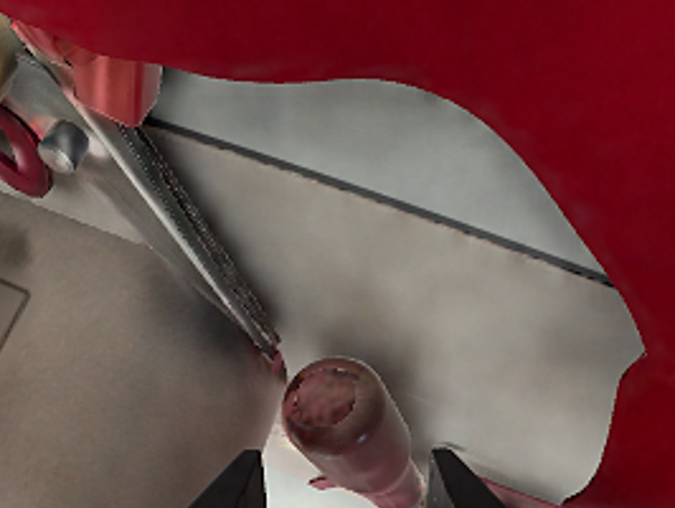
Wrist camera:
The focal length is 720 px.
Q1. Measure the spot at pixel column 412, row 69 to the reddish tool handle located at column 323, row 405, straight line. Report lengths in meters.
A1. About 0.083m.

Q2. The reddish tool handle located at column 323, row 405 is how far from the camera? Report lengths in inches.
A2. The reddish tool handle located at column 323, row 405 sits about 5.3in away.

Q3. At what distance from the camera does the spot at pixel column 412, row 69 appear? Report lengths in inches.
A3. Close to 2.6in.

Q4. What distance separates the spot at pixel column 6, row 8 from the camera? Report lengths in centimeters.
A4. 7.3cm, roughly.

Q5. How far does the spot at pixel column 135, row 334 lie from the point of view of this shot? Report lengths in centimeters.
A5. I'd say 12.9cm.

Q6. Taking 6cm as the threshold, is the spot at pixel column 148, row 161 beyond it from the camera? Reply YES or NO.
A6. YES.

